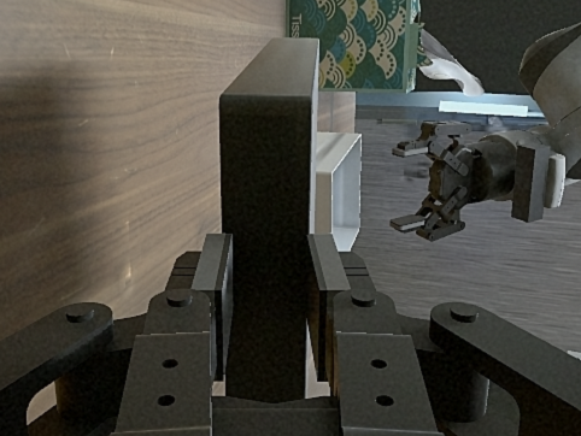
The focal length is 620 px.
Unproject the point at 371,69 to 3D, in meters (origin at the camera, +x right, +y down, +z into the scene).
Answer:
(0.082, -0.151, 0.622)

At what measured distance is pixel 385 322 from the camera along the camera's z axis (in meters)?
0.117

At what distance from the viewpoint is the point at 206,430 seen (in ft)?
0.248

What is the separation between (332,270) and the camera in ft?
0.463

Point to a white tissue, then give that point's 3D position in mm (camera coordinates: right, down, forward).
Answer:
(440,56), at (165, -179, 680)

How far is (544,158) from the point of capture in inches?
28.78

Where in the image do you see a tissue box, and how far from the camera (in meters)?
(345, 24), 0.616 meters

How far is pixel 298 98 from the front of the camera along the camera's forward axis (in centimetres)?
15.0

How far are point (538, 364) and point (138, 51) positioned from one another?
0.986ft

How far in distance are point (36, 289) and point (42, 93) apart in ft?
0.293

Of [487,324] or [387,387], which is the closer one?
[387,387]

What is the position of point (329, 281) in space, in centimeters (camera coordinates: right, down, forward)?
(0.8, 1.4, 13.6)

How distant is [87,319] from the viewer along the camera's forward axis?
0.115 m

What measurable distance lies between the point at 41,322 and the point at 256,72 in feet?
0.337

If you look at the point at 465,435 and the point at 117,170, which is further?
the point at 117,170

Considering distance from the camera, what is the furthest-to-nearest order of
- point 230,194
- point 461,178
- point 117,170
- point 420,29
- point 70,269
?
point 461,178
point 420,29
point 117,170
point 70,269
point 230,194

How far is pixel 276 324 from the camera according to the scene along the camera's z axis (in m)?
0.172

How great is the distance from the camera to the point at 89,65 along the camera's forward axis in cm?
30.4

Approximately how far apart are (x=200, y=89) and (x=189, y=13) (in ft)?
0.179
